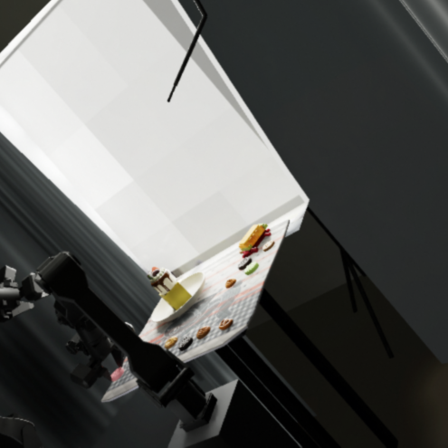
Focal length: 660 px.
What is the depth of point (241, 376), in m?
2.027
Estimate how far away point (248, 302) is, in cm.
153.0
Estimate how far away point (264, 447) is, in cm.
122.5
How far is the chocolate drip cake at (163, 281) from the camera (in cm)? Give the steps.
Physical size ≈ 7.3 cm
Endpoints: (152, 270), (171, 289)
Size in pixels = √((171 - 152)² + (289 - 270)²) = 27 px
Depth = focal length × physical size / size in pixels = 660 × 7.3 / 27 = 178.4 cm
